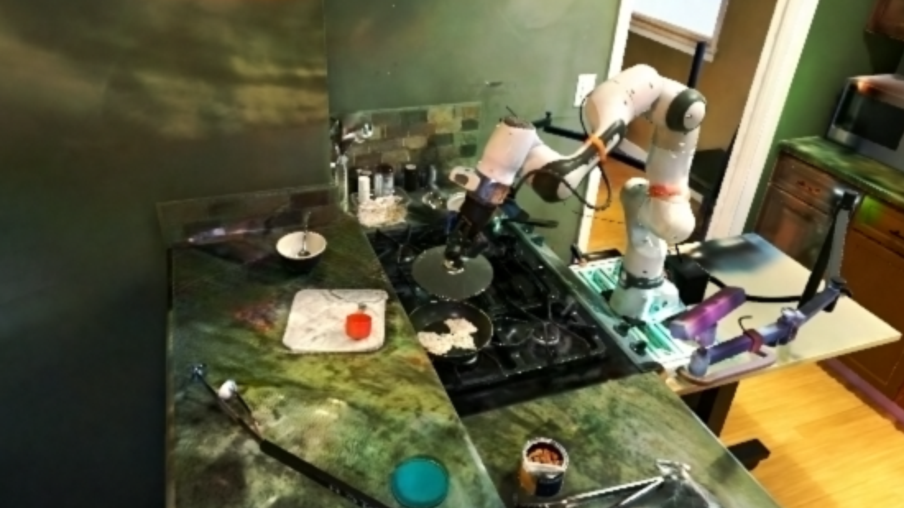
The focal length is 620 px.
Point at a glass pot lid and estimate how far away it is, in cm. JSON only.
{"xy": [423, 270], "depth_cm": 143.8}
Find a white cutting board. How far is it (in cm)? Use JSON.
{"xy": [306, 324], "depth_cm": 129.3}
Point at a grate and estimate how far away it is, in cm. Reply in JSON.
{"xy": [431, 235], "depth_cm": 190.6}
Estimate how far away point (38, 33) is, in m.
1.238
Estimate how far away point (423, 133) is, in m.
2.213
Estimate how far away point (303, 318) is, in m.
1.310
